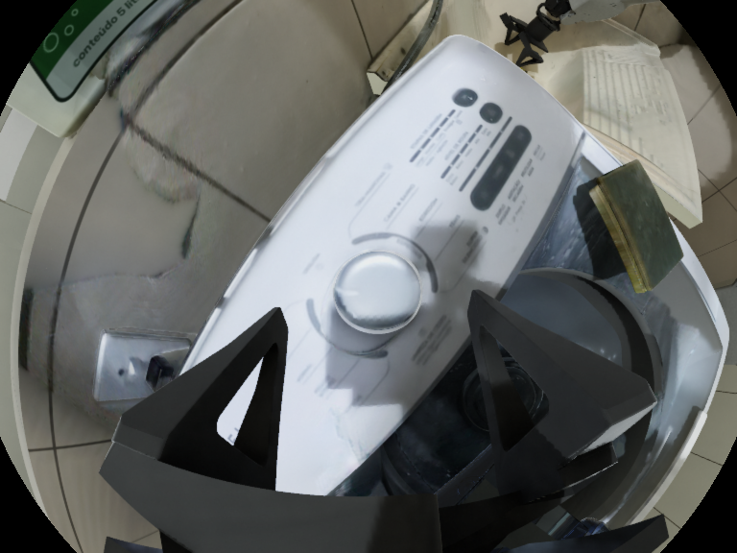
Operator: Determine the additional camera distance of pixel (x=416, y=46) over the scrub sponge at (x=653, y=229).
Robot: 16 cm
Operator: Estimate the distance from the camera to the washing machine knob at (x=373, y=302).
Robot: 17 cm
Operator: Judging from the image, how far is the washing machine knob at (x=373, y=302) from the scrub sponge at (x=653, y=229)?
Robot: 26 cm
